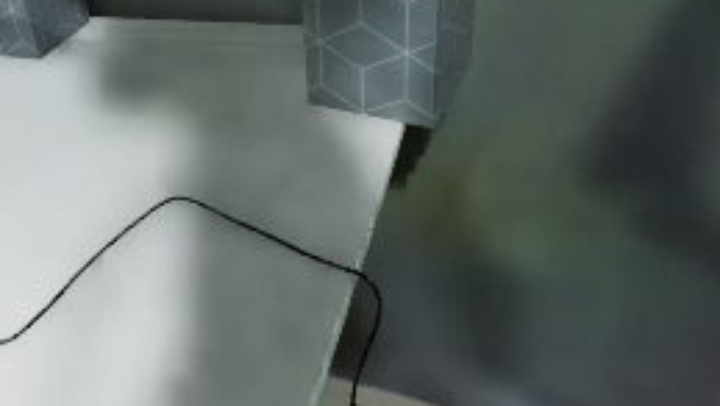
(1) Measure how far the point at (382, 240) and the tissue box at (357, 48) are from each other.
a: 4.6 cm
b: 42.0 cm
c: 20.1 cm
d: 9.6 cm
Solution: b
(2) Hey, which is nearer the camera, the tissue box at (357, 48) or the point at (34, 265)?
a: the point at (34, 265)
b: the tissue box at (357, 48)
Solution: a
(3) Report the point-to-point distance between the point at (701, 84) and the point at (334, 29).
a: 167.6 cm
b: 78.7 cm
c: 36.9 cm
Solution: c
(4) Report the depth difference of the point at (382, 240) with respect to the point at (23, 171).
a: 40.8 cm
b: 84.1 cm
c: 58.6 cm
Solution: a
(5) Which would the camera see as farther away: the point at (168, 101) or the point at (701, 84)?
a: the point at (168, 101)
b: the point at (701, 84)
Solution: b
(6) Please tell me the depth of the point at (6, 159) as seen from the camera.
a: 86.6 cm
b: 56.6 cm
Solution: b
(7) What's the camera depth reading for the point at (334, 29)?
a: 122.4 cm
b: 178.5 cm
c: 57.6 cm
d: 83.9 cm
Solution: c
